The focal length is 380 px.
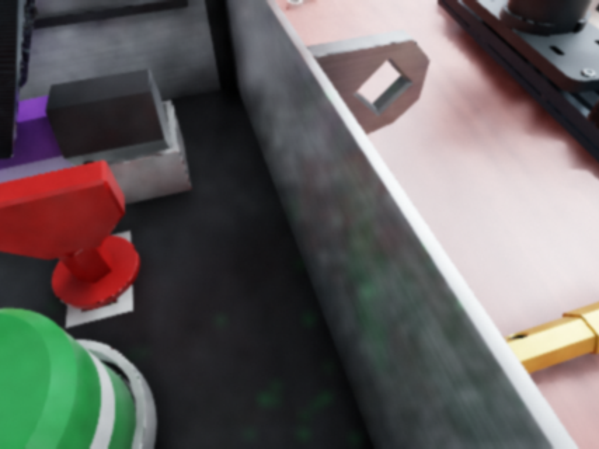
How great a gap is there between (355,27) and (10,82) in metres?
0.40

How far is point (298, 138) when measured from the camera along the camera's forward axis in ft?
0.33

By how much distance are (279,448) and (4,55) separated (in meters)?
0.12

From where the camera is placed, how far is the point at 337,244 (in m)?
0.09

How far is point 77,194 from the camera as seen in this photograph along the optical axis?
0.334 feet

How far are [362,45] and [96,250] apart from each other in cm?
10.3

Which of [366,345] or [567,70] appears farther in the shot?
[567,70]

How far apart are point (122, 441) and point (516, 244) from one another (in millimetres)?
231

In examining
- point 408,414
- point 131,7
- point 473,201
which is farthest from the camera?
point 473,201

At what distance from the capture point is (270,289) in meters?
0.13

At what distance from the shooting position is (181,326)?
0.12 m

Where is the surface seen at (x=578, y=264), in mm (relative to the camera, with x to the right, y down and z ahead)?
(163, 23, 227)

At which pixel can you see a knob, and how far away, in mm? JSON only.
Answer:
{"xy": [82, 239], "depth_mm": 114}

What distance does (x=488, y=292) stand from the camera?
21.5 cm

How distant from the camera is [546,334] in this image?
181 mm

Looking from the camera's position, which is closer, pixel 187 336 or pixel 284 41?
pixel 284 41

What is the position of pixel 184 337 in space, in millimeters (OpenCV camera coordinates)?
(-37, 37, 120)

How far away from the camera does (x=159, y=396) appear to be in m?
0.11
